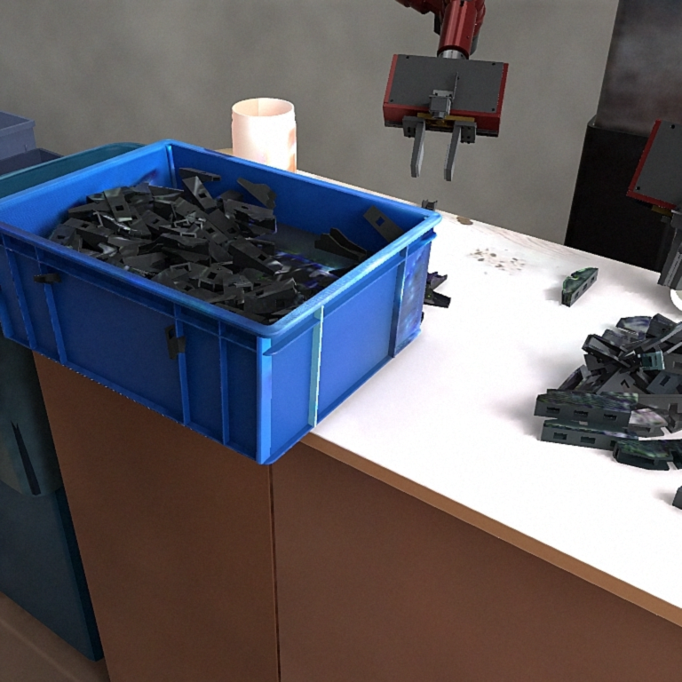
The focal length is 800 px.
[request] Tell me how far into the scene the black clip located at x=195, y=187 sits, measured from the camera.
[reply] 78.9 cm.
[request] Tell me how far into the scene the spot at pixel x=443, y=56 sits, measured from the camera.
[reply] 104.0 cm.
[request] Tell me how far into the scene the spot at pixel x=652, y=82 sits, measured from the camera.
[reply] 115.3 cm.
